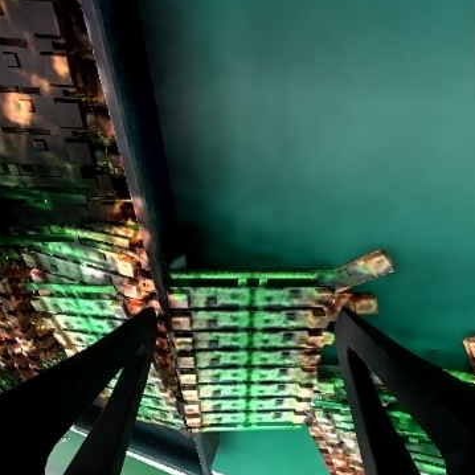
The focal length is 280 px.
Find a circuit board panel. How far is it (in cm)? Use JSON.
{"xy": [217, 379], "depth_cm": 13.3}
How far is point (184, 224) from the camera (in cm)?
12.0
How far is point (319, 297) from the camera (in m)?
0.109
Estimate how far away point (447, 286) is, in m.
0.097
